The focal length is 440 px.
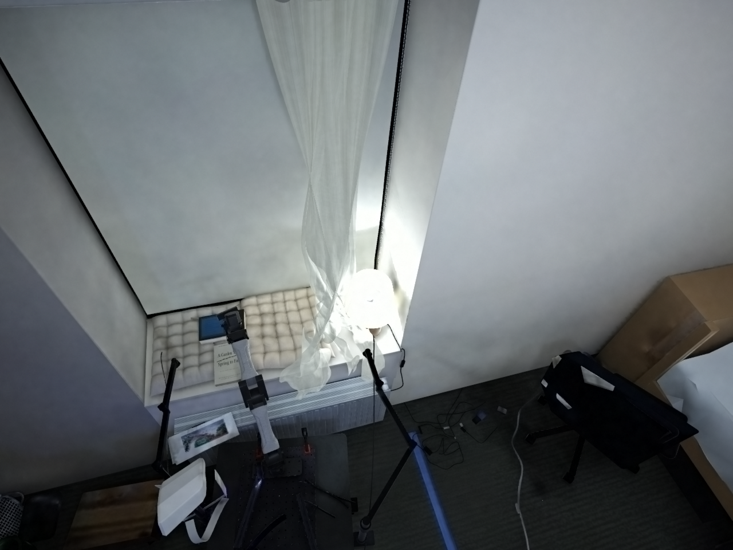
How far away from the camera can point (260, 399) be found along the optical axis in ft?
5.496

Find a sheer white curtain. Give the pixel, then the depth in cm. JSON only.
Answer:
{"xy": [345, 50], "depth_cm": 120.0}

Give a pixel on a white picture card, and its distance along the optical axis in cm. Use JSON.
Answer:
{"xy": [217, 430], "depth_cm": 212.8}

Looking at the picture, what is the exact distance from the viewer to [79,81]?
132.2 cm

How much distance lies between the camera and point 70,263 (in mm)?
1499

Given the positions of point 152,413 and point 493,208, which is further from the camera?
point 152,413

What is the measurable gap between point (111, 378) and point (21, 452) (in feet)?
2.400

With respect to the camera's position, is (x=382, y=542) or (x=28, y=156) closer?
(x=28, y=156)

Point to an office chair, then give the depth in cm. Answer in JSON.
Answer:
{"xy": [650, 414], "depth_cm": 203.6}

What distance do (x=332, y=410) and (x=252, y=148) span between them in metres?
1.390

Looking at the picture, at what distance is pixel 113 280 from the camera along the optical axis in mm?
1883

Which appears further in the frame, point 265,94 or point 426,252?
point 426,252

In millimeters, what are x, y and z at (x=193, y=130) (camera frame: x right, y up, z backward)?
(-605, 505, -1539)

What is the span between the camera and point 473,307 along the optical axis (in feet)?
7.058

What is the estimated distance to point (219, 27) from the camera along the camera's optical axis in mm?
1314

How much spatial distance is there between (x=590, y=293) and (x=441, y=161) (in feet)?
4.826

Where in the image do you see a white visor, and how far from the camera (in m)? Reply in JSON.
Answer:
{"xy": [186, 496], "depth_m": 1.405}

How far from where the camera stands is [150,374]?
208.2 cm

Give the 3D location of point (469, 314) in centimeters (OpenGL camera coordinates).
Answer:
(51.6, -19.6, -219.3)

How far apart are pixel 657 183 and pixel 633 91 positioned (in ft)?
1.880

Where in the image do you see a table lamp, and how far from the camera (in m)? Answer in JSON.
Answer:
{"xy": [358, 309], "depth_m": 2.047}

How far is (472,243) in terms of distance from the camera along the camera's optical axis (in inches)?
69.00
